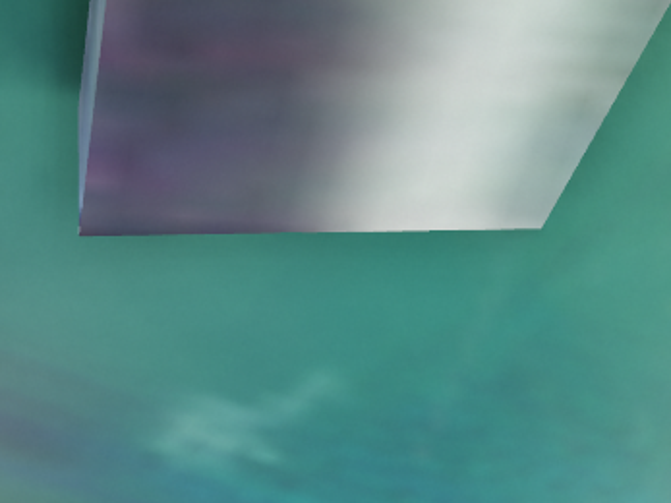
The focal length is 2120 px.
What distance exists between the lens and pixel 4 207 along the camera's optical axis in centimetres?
13.8

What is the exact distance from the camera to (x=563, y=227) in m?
0.14

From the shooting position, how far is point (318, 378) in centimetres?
15.4

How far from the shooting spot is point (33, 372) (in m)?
0.15

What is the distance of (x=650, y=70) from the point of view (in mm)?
133

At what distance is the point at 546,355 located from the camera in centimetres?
15.5

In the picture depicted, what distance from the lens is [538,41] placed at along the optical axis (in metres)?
0.12

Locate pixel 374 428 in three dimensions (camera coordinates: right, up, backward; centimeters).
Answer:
(0.3, -1.3, -16.0)

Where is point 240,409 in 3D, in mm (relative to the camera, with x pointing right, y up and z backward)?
(-7, -11, -156)

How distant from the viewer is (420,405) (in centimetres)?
15.8

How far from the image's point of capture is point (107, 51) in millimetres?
112
